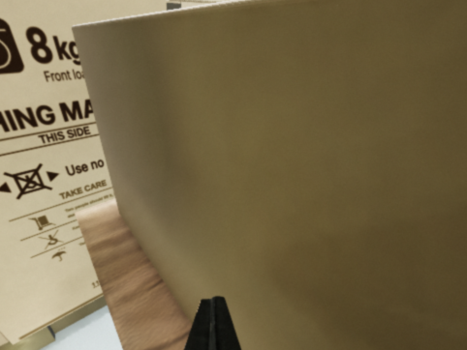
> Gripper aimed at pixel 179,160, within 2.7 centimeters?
No
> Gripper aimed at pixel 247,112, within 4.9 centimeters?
No
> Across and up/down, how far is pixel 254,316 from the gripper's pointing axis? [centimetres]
The alignment correction needed for pixel 254,316 in gripper coordinates is 2.0 centimeters right and 1.8 centimeters down.
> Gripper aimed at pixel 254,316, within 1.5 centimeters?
No
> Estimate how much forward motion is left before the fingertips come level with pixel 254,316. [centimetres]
The fingertips would draw level with pixel 254,316 after a forward move of 0.9 centimeters.
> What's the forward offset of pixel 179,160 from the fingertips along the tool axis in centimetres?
The fingertips would draw level with pixel 179,160 after a forward move of 4.9 centimeters.
